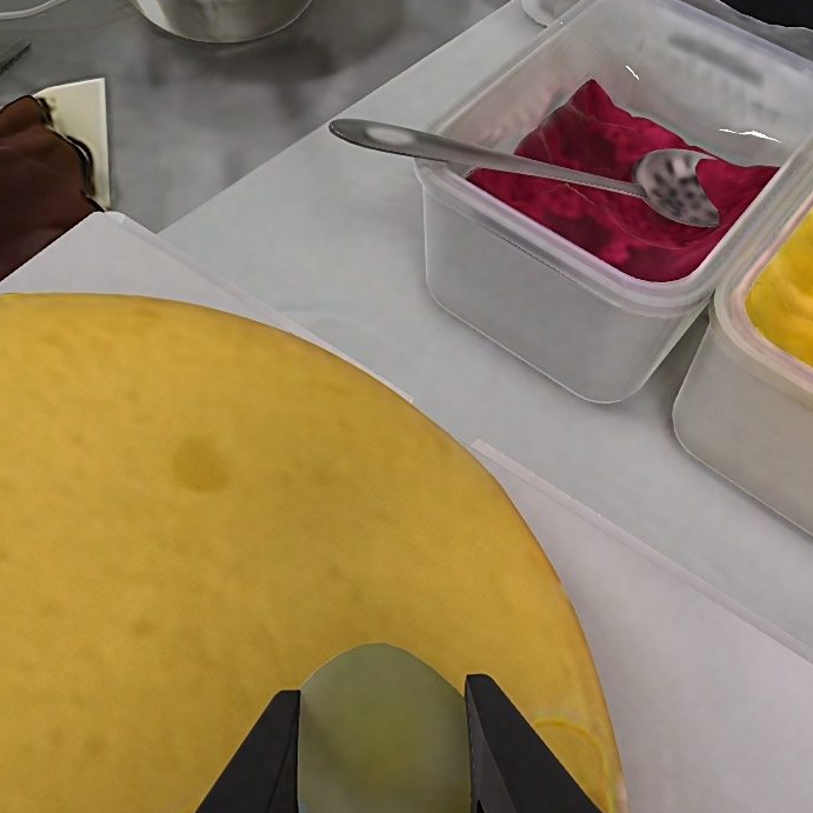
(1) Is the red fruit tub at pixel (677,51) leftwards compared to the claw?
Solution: no
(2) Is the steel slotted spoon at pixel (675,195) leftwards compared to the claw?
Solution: no
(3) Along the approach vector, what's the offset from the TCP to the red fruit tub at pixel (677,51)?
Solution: 36.9 centimeters
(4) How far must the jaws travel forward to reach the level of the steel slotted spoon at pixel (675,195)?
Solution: 39.2 centimeters
